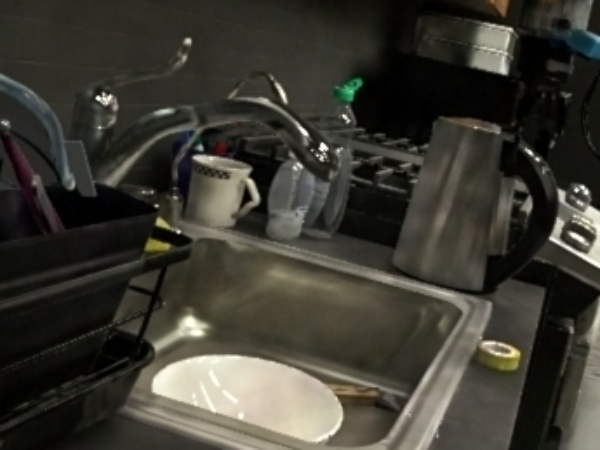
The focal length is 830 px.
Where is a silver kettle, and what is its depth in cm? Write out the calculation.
Location: (465, 204)
Edge pixels: (414, 190), (552, 231)
Size in the image = sqrt((552 - 414)^2 + (231 - 190)^2) = 144 px
Actual size ≈ 19.7 cm
Depth = focal length * actual size / size in the image = 830 * 19.7 / 144 = 113.5 cm
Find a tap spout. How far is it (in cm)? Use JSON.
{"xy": [124, 157], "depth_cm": 84.1}
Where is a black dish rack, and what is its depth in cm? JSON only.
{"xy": [2, 442], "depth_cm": 43.2}
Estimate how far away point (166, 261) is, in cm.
52.6
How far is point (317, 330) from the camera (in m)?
1.080
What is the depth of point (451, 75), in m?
2.107
